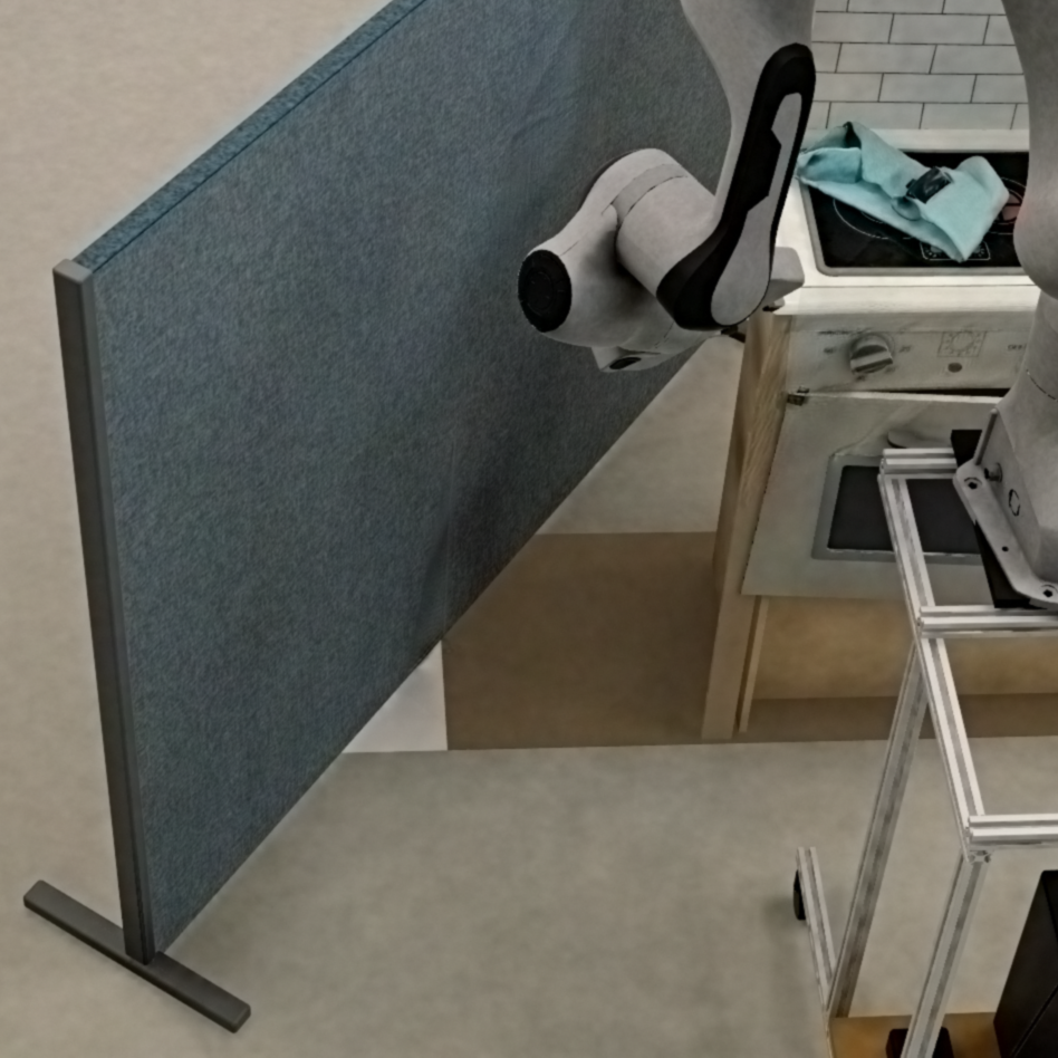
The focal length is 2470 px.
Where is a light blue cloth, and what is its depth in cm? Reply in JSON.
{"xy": [933, 211], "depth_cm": 244.1}
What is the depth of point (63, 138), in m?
3.555
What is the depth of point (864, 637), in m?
2.831
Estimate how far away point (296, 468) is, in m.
2.386
